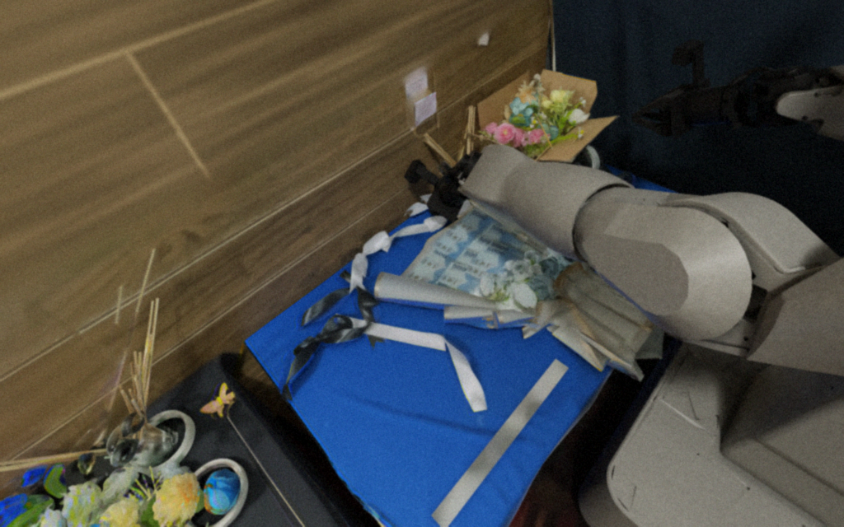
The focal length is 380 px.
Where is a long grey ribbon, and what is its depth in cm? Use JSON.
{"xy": [518, 422], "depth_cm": 58.6}
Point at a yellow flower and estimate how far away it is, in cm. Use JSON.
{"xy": [184, 498], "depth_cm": 49.6}
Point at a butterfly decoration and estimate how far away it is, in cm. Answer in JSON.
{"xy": [207, 409], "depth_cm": 62.5}
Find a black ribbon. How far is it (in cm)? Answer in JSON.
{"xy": [334, 333], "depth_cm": 69.7}
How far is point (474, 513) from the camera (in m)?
0.520
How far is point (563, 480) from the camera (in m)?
0.782
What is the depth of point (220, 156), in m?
0.526
